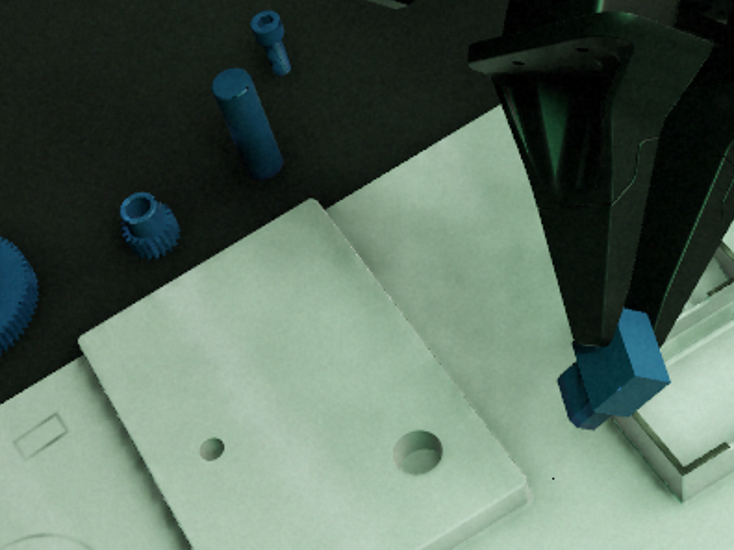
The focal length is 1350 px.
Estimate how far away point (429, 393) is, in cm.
46.1
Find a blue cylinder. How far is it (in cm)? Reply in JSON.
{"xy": [234, 104], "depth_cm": 51.1}
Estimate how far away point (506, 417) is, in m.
0.464
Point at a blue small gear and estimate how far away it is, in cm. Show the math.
Location: (152, 234)
Opposite edges: (132, 194), (162, 255)
Span in the image = sqrt((162 - 132)^2 + (255 - 194)^2) = 68 px
Real span ≈ 2.7 cm
Depth = focal length * real span / span in the image = 1350 * 2.7 / 68 = 53.6 cm
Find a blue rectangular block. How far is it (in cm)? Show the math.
Location: (592, 386)
Opposite edges: (563, 403), (655, 342)
Span in the image = sqrt((655 - 563)^2 + (403 - 342)^2) = 110 px
Real span ≈ 2.8 cm
Depth = focal length * real span / span in the image = 1350 * 2.8 / 110 = 34.4 cm
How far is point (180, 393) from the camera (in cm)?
48.6
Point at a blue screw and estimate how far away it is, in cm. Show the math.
Location: (260, 26)
Opposite edges: (261, 11), (283, 75)
Span in the image = sqrt((283 - 261)^2 + (75 - 11)^2) = 68 px
Real span ≈ 3.0 cm
Depth = focal length * real span / span in the image = 1350 * 3.0 / 68 = 59.6 cm
